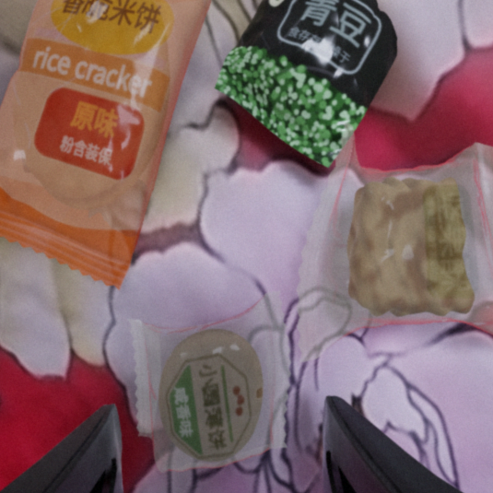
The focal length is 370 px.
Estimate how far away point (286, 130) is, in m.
0.116
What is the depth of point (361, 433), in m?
0.075
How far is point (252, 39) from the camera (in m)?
0.113
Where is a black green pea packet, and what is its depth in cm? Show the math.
Pixel: (286, 76)
Endpoints: (248, 24), (375, 94)
Span in pixels = √((375 − 248)² + (94 − 24)²) = 145 px
Physical span ≈ 4.4 cm
Depth = focal length × physical span ÷ span in pixels = 370 × 4.4 ÷ 145 = 11.2 cm
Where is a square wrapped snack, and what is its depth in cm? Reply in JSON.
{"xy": [375, 279], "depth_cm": 9.6}
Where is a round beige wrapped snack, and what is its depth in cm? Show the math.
Pixel: (215, 392)
Endpoints: (137, 400), (290, 371)
Span in pixels = √((290 − 137)² + (400 − 371)²) = 156 px
Physical span ≈ 4.6 cm
Depth = focal length × physical span ÷ span in pixels = 370 × 4.6 ÷ 156 = 10.9 cm
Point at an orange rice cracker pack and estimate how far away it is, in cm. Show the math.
Pixel: (96, 191)
Endpoints: (19, 62), (170, 120)
Span in pixels = √((170 − 19)² + (120 − 62)²) = 162 px
Physical span ≈ 4.4 cm
Depth = focal length × physical span ÷ span in pixels = 370 × 4.4 ÷ 162 = 10.0 cm
